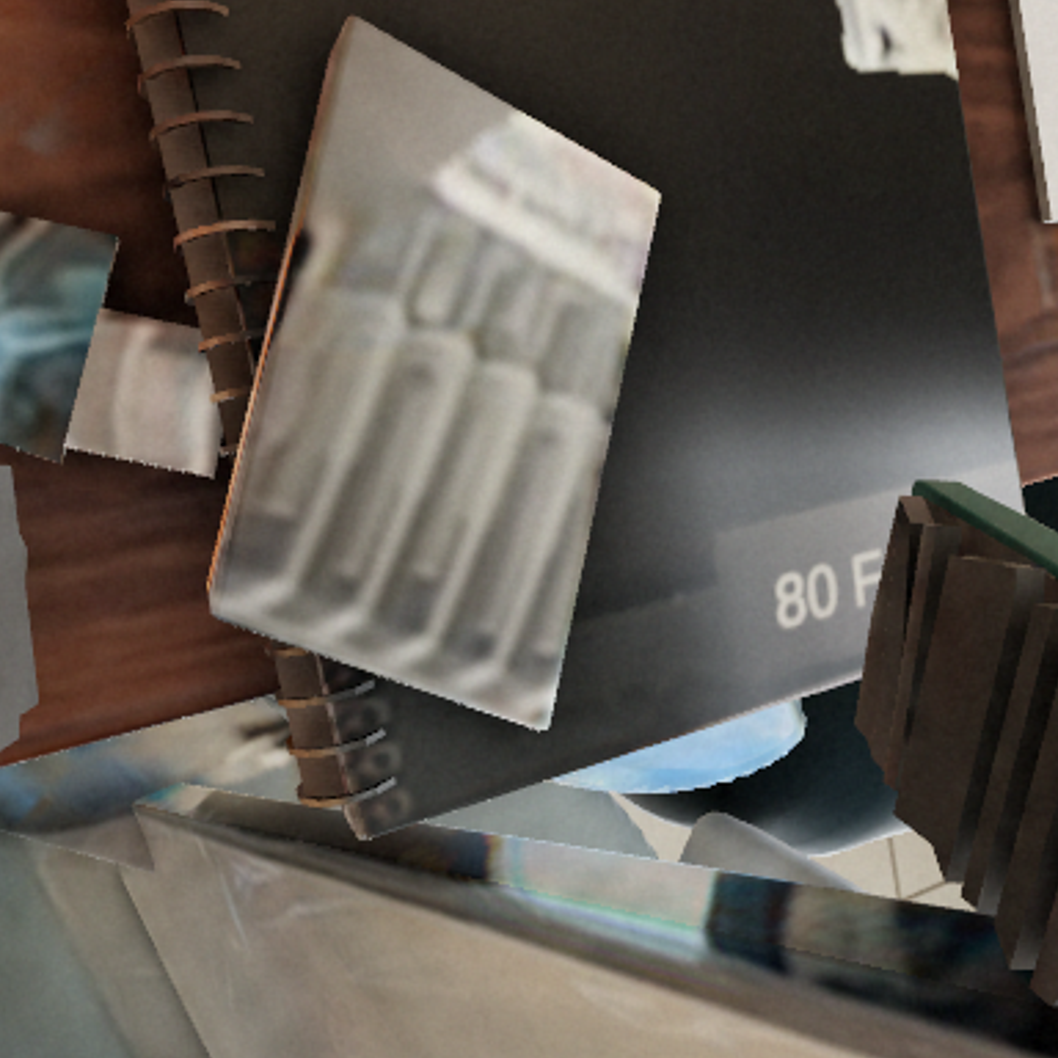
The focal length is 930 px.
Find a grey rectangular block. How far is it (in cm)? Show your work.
Pixel: (472, 431)
Endpoints: (374, 672), (506, 102)
Span in the image = √((506 - 374)² + (672 - 102)²) = 585 px
True span ≈ 9.2 cm
Depth = focal length · true span / span in the image = 930 · 9.2 / 585 = 14.6 cm
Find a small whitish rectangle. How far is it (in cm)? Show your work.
Pixel: (136, 378)
Endpoints: (138, 462), (167, 322)
Span in the image = √((167 - 138)² + (462 - 322)²) = 143 px
True span ≈ 2.4 cm
Depth = focal length · true span / span in the image = 930 · 2.4 / 143 = 15.6 cm
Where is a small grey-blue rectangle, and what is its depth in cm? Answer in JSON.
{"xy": [48, 287], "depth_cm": 14.9}
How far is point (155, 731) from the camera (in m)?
0.395
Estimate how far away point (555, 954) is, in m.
0.218
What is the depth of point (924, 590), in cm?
7.2
